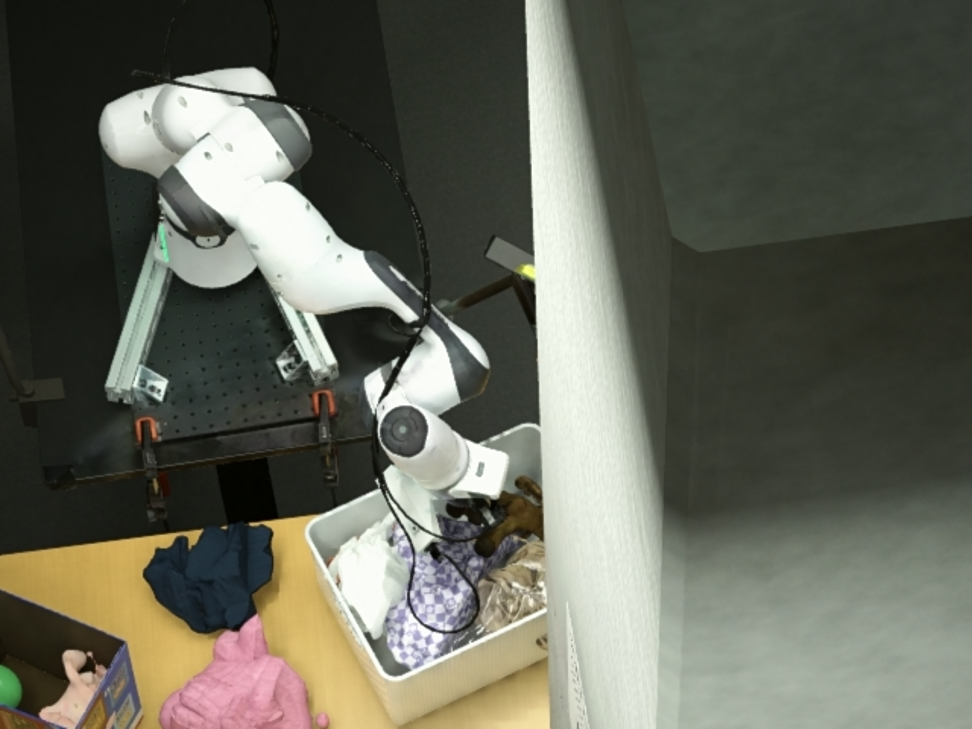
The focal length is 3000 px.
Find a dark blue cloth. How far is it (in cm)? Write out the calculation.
Pixel: (233, 555)
Endpoints: (149, 585), (271, 573)
Apparent size = √((271 − 149)² + (585 − 573)²) = 123 px
True size ≈ 18.1 cm
Distance from the camera = focal length × true size / apparent size = 3000 × 18.1 / 123 = 441.5 cm
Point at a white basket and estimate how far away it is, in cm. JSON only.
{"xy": [407, 690], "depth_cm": 420.5}
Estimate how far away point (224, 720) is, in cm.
420.1
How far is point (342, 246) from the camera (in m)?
3.991
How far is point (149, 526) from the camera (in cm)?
535.7
